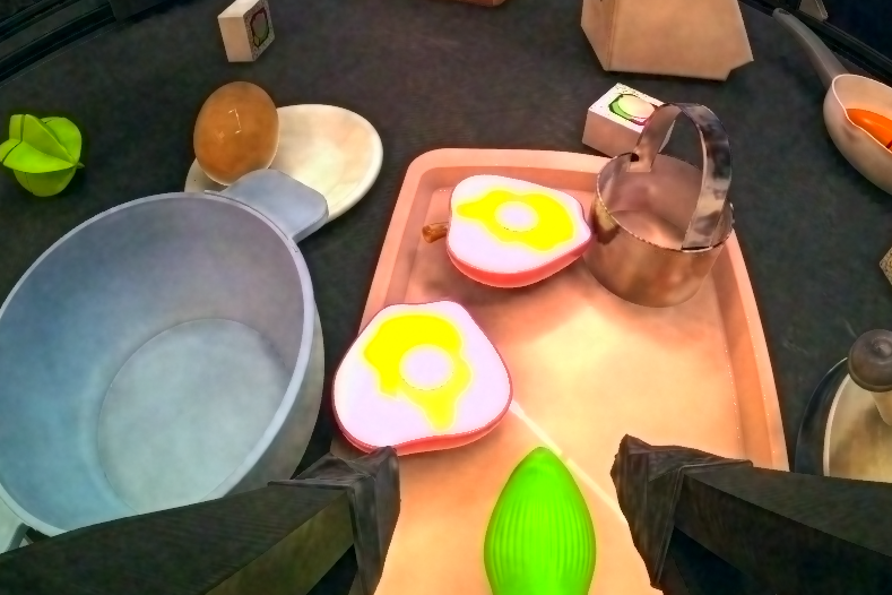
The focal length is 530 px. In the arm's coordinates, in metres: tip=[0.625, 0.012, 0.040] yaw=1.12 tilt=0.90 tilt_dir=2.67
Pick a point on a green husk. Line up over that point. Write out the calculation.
Green husk: at (524, 577)
Spot straight below the gripper: (490, 519)
Error right in the image: about 0.010 m
Error up in the image: about -0.020 m
Image right, in the arm's axes = (cos(yaw), sin(yaw)) = (cos(1.12), sin(1.12)) = (0.436, 0.900)
Image up, in the arm's axes = (-sin(yaw), cos(yaw)) = (-0.900, 0.436)
Move = error right * image right + error up * image up = 0.010 * (0.436, 0.900) + (-0.020) * (-0.900, 0.436) = (0.022, 0.000) m
New position = tip + move = (0.625, 0.012) + (0.022, 0.000) = (0.647, 0.012) m
Distance to move = sqrt(0.022^2 + 0.000^2) = 0.022 m
Lined up before moving (within 0.02 m)? 0.022 >= 0.02, so no
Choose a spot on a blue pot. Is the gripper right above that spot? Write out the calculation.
Blue pot: at (128, 342)
Spot straight below the gripper: (490, 519)
Error right in the image: about -0.141 m
Error up in the image: about 0.053 m
Image right, in the arm's axes = (cos(yaw), sin(yaw)) = (cos(1.12), sin(1.12)) = (0.436, 0.900)
Image up, in the arm's axes = (-sin(yaw), cos(yaw)) = (-0.900, 0.436)
Move = error right * image right + error up * image up = -0.141 * (0.436, 0.900) + 0.053 * (-0.900, 0.436) = (-0.109, -0.104) m
New position = tip + move = (0.625, 0.012) + (-0.109, -0.104) = (0.516, -0.092) m
Distance to move = sqrt((-0.109)^2 + (-0.104)^2) = 0.151 m
Lined up (within 0.02 m)? 0.151 >= 0.02, so no
